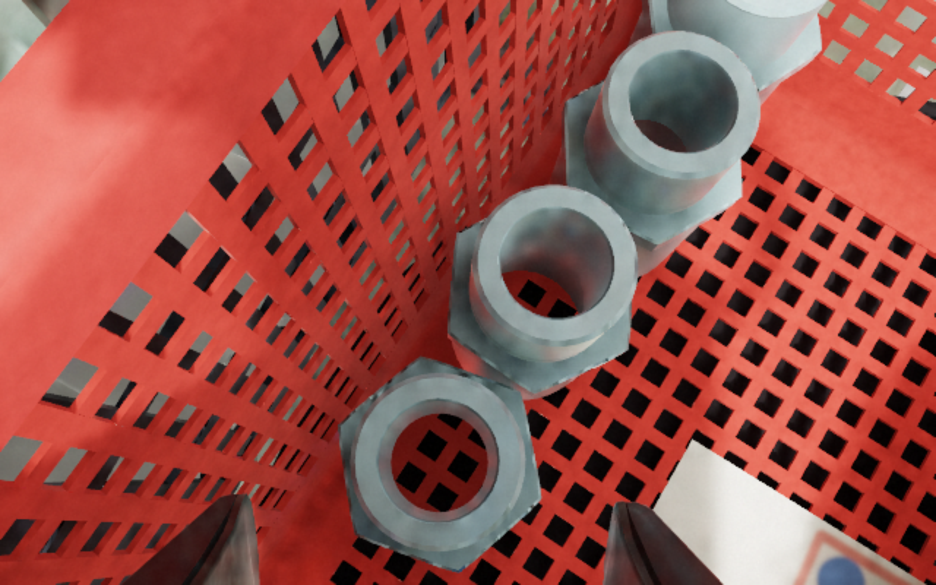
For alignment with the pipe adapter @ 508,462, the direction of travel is right.
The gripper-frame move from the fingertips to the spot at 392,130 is 0.005m left, 0.038m up and 0.037m forward.
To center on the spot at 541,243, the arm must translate right.
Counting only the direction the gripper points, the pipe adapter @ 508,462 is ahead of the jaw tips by 0.022m.
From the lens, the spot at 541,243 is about 0.149m away.
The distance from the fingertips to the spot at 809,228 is 0.134m.
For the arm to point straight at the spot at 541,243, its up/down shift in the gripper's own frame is 0.008m up.
